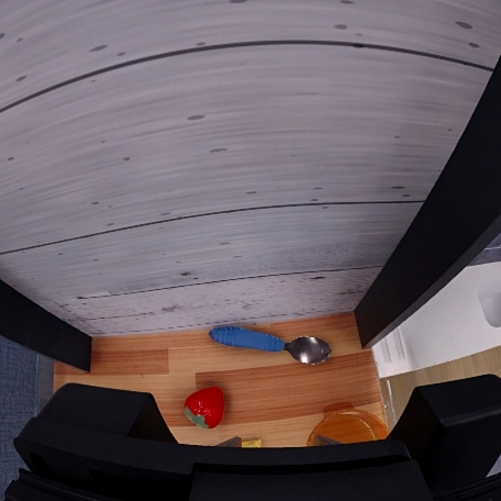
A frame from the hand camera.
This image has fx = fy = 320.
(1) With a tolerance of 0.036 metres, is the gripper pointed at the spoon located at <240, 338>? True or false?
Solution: false
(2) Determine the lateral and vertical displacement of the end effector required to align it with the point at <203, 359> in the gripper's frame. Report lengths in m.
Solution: The in-plane displacement from the gripper axis to the point at <203, 359> amounts to 0.078 metres left and 0.077 metres down.
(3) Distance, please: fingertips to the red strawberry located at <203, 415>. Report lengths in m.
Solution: approx 0.163 metres
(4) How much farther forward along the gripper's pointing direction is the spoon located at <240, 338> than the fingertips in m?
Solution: Looks like 0.186 metres.
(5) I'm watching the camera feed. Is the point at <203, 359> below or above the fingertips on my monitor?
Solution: The point at <203, 359> appears above the fingertips in the 2D image.
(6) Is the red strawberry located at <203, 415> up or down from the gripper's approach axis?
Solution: In the gripper's frame, pointing straight at the red strawberry located at <203, 415> requires the gripper to move down.
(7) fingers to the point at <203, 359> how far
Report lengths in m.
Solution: 0.213 metres from the fingertips.
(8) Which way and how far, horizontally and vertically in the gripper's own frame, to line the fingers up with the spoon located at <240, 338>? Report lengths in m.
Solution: It's 0.036 metres left and 0.050 metres down in the gripper's frame.
